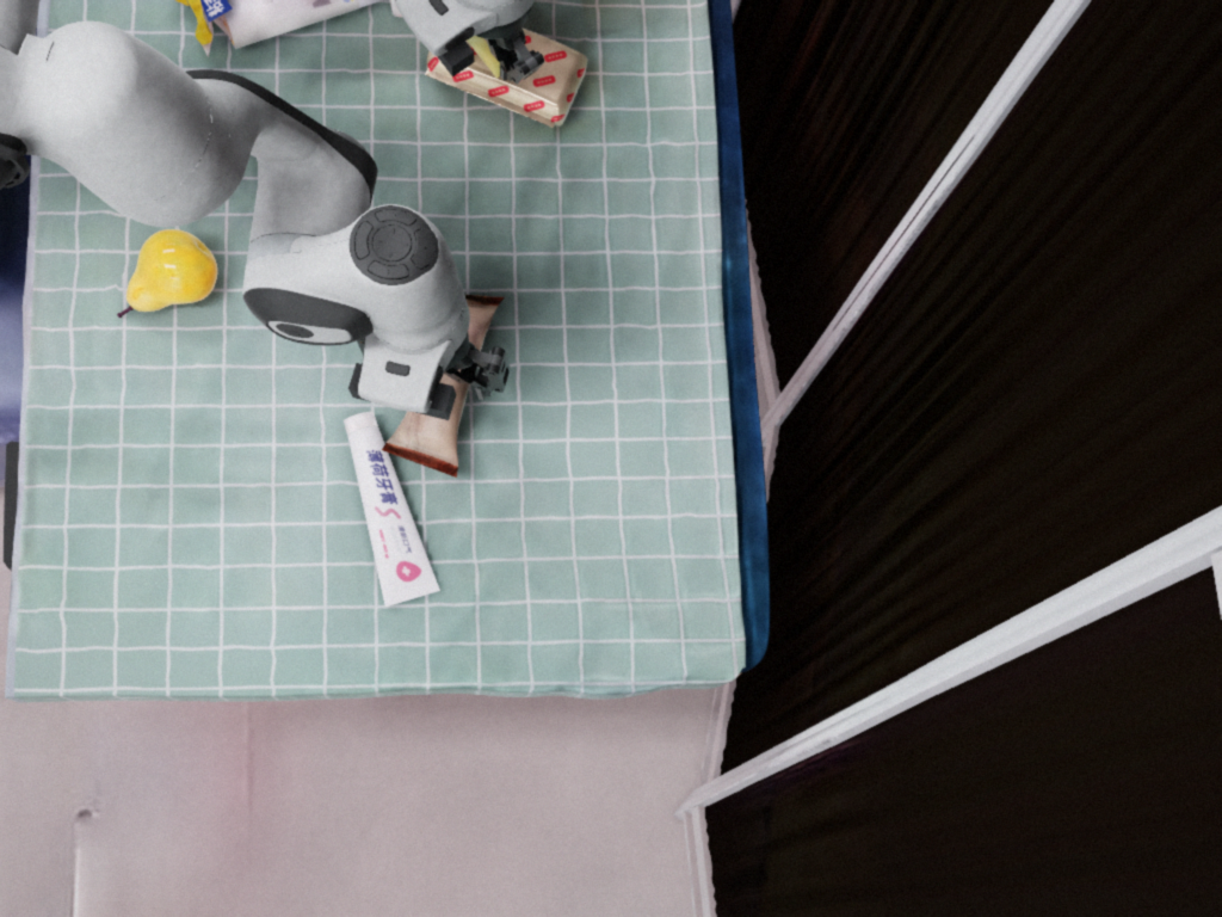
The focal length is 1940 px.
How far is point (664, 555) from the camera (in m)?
1.896
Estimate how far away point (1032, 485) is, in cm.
131.9
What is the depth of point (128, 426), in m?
1.873
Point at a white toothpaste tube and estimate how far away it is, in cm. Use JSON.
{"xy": [405, 560], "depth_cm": 185.8}
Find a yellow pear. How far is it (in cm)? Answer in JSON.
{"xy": [174, 278], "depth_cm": 184.8}
